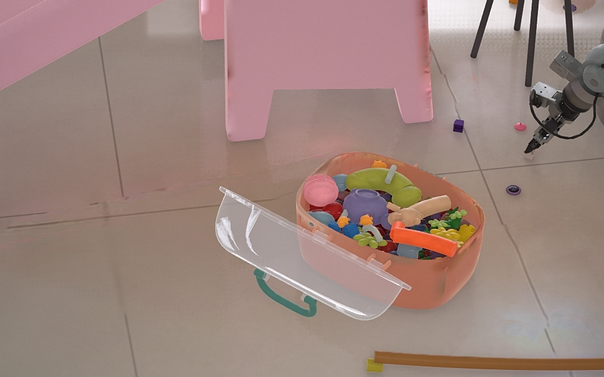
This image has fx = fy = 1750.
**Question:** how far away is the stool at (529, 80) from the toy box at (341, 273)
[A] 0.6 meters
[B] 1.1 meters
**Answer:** B

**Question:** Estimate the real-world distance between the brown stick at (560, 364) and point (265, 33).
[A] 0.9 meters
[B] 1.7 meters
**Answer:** A

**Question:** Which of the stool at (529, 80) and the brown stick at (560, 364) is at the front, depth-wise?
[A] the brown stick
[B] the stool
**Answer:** A

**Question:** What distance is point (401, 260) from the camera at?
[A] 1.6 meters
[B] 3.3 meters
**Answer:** B

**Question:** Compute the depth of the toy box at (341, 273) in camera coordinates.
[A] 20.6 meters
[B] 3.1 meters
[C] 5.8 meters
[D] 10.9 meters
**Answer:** B

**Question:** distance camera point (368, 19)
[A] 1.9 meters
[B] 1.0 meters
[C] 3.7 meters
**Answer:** C

